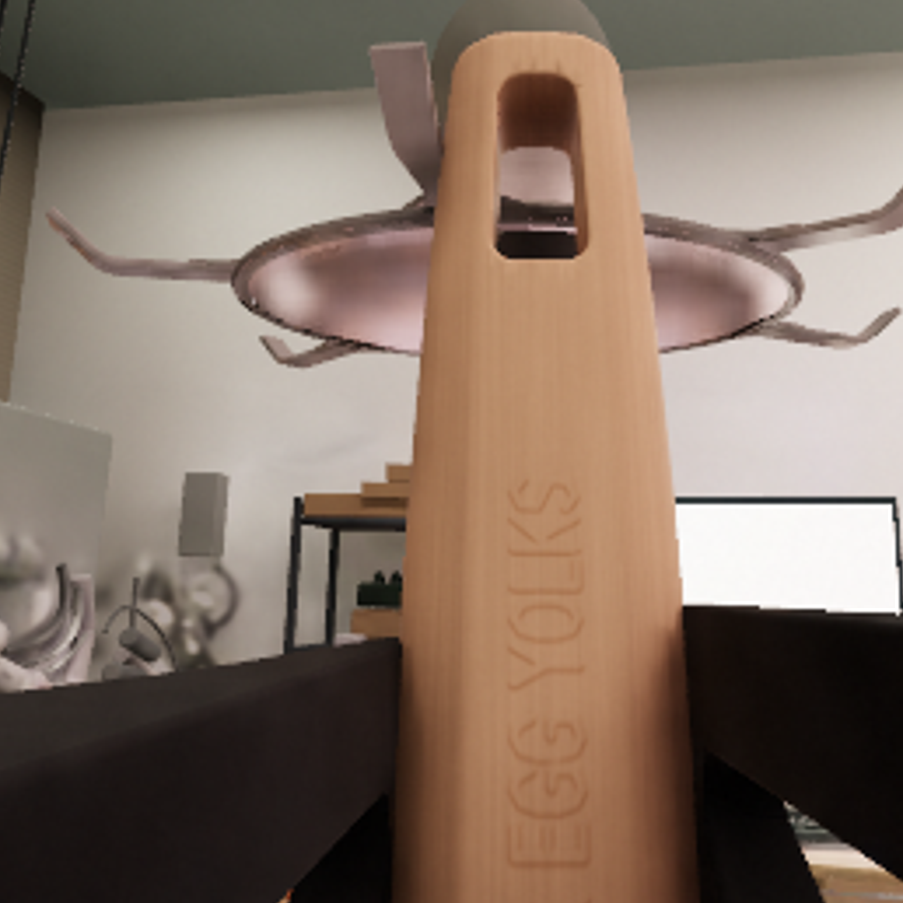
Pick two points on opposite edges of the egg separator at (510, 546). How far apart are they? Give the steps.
True span: about 2.2 cm
Edges: (406, 546), (679, 546)
Apparent span = 679 - 406 = 273 px
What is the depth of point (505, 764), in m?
0.072
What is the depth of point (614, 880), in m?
0.069
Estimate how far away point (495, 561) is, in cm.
7.8
